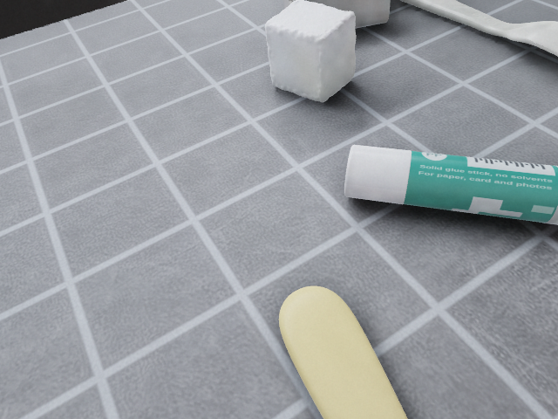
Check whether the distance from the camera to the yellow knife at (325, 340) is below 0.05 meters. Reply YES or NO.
NO.
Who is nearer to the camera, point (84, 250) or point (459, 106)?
point (84, 250)
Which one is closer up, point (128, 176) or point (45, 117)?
point (128, 176)
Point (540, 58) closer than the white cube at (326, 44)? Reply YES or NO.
NO.
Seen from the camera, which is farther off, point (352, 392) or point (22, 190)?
point (22, 190)
